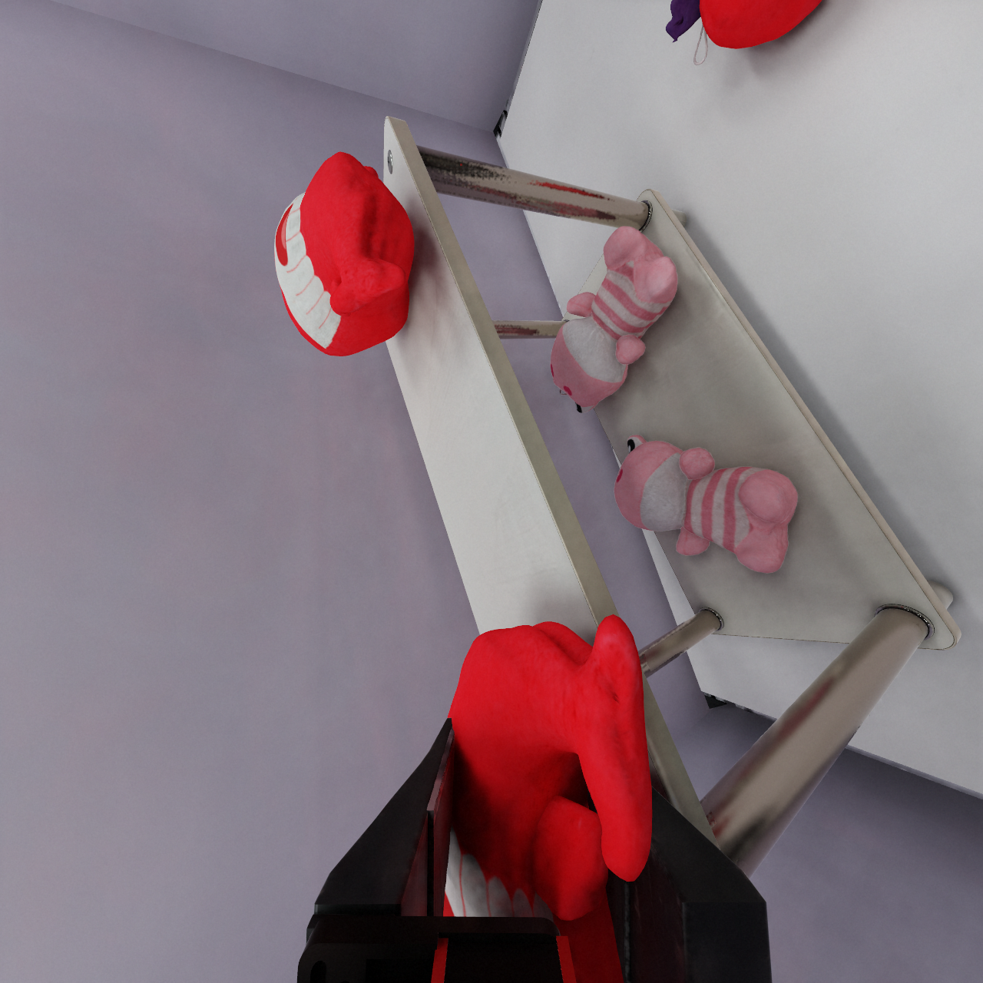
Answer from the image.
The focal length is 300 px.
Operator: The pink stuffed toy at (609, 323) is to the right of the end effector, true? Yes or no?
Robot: Yes.
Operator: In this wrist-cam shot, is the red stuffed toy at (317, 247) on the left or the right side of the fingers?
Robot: Looks like left.
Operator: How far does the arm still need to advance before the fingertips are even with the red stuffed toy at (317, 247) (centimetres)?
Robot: Roughly 1.3 cm.
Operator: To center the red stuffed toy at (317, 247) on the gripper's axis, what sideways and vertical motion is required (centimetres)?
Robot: The gripper should go 12.6 cm to the left and 29.0 cm up.
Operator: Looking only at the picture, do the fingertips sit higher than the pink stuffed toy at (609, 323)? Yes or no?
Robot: No.
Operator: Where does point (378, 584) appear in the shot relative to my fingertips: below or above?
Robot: In the shot, point (378, 584) is above the fingertips.
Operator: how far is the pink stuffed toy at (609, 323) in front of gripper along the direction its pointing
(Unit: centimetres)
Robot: Approx. 15.8 cm.
